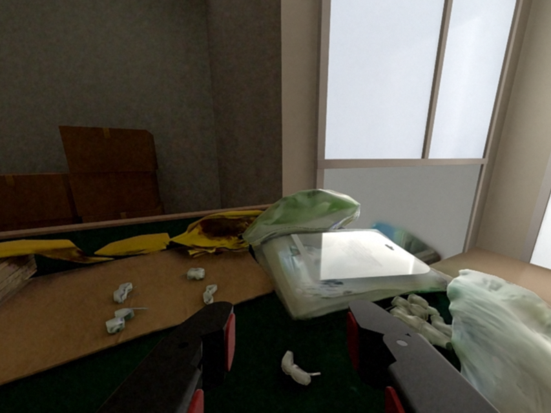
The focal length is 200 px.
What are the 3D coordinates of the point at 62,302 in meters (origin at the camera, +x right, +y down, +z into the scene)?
(-0.301, 0.138, 0.308)

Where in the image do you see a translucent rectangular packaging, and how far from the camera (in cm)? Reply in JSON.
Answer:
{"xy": [332, 247], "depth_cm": 37.1}

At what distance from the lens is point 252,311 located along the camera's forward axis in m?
0.278

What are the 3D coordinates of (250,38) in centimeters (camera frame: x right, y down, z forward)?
(-13.5, -98.0, 119.1)

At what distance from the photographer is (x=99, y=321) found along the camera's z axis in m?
0.268

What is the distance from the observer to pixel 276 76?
3.061 ft

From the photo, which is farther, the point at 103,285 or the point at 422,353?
the point at 103,285

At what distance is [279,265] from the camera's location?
1.083ft

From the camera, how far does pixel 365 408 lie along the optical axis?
164 mm

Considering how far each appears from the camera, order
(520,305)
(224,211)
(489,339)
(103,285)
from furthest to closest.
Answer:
(224,211) > (103,285) > (520,305) > (489,339)

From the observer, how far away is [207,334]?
139 millimetres

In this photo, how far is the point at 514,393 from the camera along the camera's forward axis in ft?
0.412

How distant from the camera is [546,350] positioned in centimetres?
13.8

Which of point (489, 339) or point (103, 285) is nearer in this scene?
point (489, 339)

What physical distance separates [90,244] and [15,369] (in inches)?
14.82

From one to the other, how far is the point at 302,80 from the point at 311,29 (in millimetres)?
215

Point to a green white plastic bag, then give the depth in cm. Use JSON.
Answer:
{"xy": [341, 210], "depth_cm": 54.3}

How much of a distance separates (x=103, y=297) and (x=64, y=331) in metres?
0.060

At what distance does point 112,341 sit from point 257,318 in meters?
0.162
